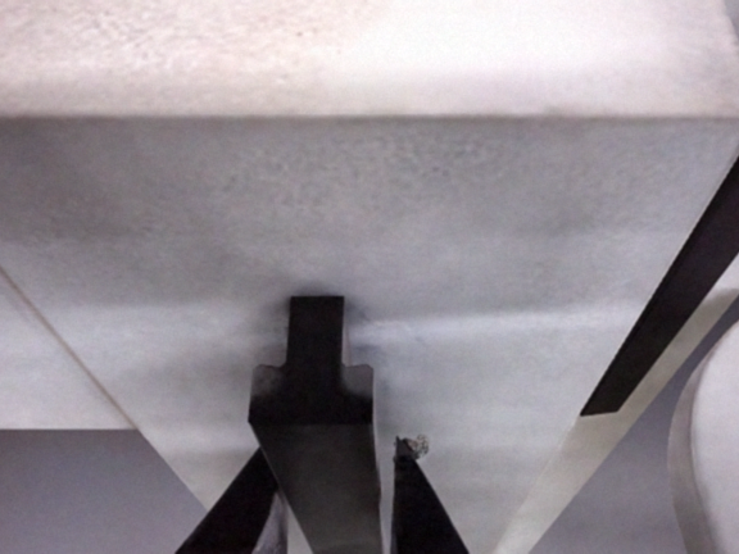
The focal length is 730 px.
Please report the distance between the lens and point [400, 241]. Reply in plain English. Answer: Approximately 0.070m.
How far away from the viewer does point [524, 413] sit? Reply in plain English. Answer: Depth: 0.109m.
What distance is point [631, 369] from the camera at? Reply in plain English. Answer: The depth is 0.197m.
From the camera's point of view, is point [554, 249] or point [167, 395] farther away? Reply in plain English. Answer: Point [167, 395] is further.
Given 0.24m, is point [507, 400] nearer the camera than that? Answer: yes
What depth would a depth sensor at the camera report for point [303, 421]? Reply in plain English. Answer: Estimated at 0.072m.
